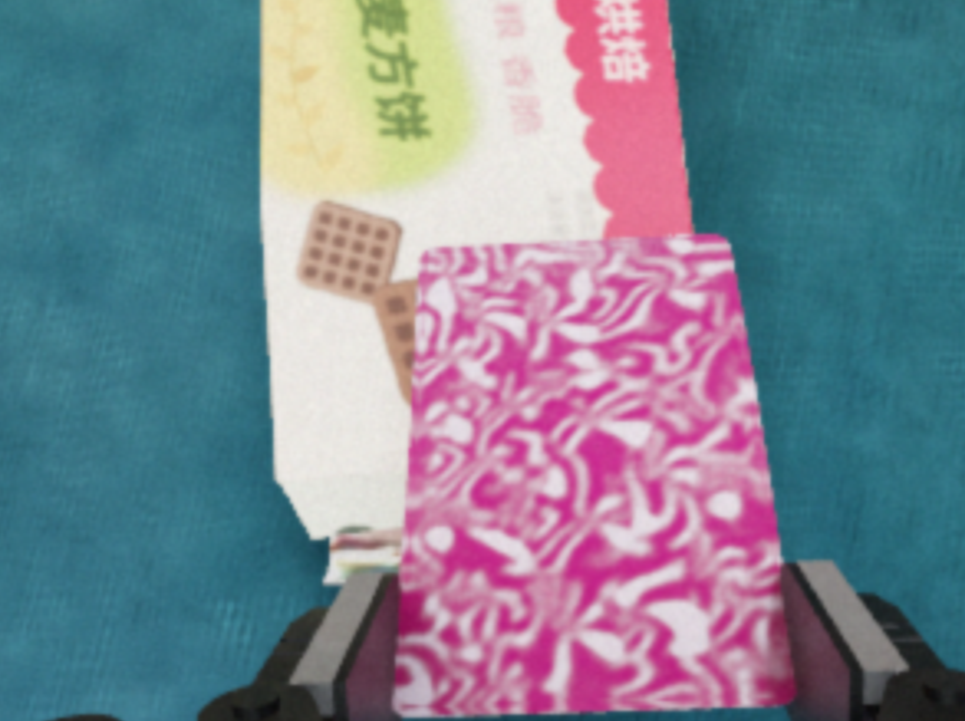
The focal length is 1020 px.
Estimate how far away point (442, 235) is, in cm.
23.9
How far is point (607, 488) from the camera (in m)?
0.160
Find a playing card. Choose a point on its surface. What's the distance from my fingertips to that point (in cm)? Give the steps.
Where the fingertips would meet: pixel (590, 637), depth ≈ 14.9 cm
Playing card: pixel (637, 511), depth ≈ 15.7 cm
Forward = object depth − fingertip depth = 15.7 − 14.9 = 0.8 cm
Right of the fingertips ≈ 0.8 cm
Down from the fingertips ≈ -1.7 cm
Total distance = √(forward² + right² + down²) = √(0.8² + 0.8² + (-1.7)²) = 2.0 cm
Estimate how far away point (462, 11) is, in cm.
25.0
